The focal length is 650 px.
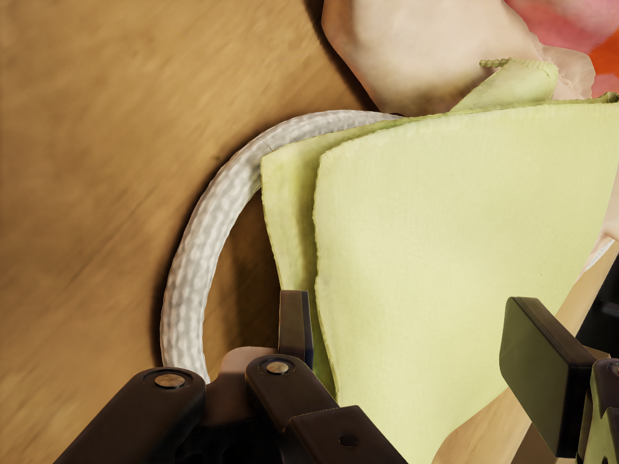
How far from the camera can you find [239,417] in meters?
0.116

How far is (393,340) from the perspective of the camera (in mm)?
223

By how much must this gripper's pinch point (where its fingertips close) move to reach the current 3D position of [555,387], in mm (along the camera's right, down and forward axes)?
(27, 9, -34)

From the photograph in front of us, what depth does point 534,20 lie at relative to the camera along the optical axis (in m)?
0.240

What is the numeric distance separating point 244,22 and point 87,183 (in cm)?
7.1

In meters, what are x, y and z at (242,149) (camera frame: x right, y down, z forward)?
(-0.021, -0.026, 0.203)

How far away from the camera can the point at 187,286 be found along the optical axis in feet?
0.635

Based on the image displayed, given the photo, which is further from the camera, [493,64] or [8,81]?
[493,64]

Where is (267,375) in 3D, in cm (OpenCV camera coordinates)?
(-0.7, 2.5, 11.6)

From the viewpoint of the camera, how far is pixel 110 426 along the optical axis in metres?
0.099

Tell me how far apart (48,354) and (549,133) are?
0.554 feet

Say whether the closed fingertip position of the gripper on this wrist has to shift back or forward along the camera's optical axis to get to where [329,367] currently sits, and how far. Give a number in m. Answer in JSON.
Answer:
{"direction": "forward", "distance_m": 0.046}

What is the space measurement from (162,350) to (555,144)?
14.4 centimetres

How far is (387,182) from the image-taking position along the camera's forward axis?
202 millimetres

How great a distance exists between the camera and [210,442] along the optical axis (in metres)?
0.113

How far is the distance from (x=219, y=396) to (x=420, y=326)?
12.1 cm

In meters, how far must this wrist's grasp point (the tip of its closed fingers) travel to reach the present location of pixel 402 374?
0.067

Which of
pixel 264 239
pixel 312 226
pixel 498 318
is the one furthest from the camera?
pixel 498 318

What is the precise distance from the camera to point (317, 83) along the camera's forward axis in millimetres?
233

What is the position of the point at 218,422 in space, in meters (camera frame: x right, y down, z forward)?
(-0.016, 0.033, 0.114)

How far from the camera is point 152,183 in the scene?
0.190m

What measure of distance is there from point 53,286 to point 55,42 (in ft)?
0.206

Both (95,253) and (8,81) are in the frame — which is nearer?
(8,81)

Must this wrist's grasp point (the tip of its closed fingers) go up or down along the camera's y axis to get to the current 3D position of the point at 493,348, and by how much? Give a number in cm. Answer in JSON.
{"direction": "down", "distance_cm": 2.4}

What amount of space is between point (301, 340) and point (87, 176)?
8.0cm

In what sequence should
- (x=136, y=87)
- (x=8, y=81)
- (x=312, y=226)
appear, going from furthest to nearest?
(x=312, y=226), (x=136, y=87), (x=8, y=81)
